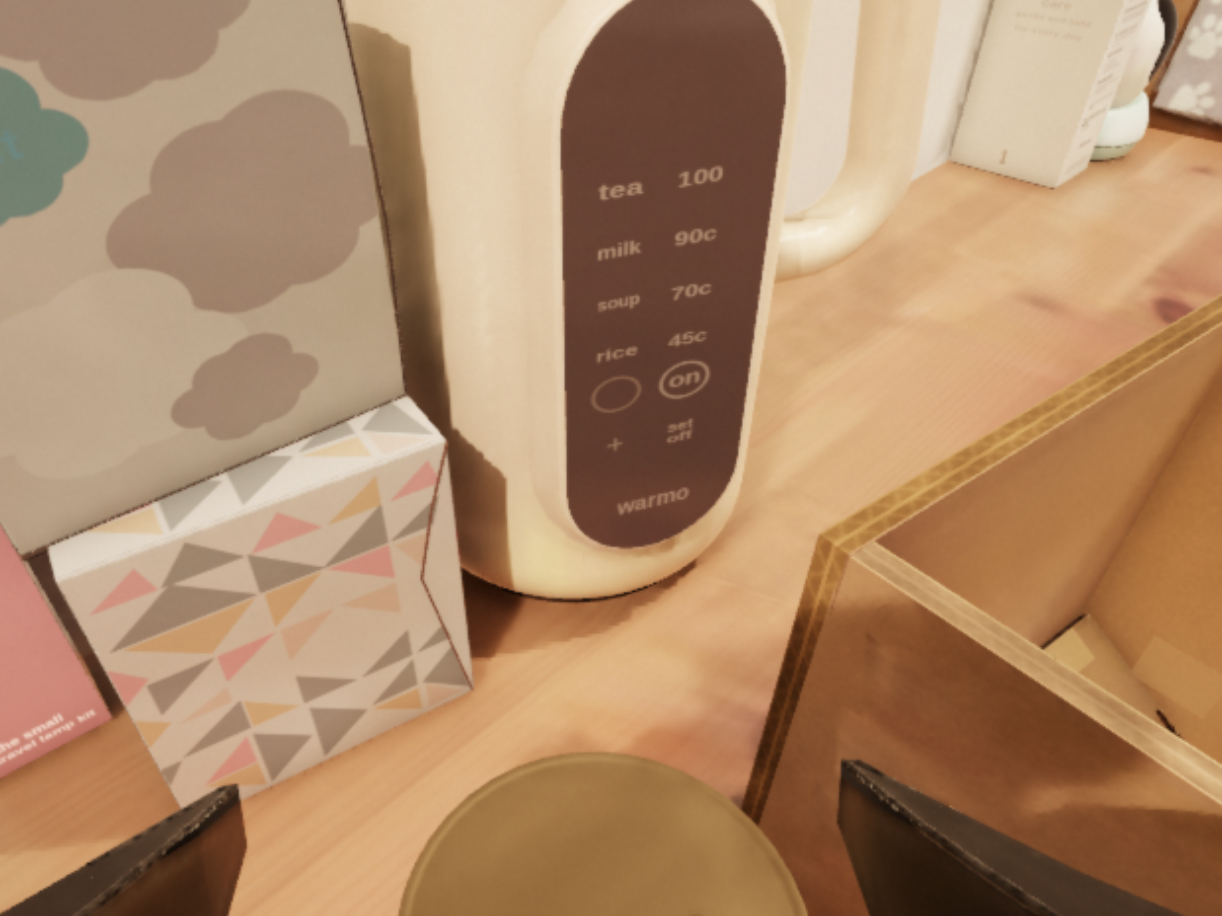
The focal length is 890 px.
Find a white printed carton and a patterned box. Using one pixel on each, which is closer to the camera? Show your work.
White printed carton: at (1053, 18), depth ≈ 61.8 cm
Patterned box: at (352, 571), depth ≈ 27.3 cm
Depths: 27.3 < 61.8
Closer: patterned box
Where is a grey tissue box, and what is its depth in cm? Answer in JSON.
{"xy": [32, 267], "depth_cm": 19.6}
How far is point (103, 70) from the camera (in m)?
0.184
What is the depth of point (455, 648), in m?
0.321
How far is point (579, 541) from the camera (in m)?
0.333
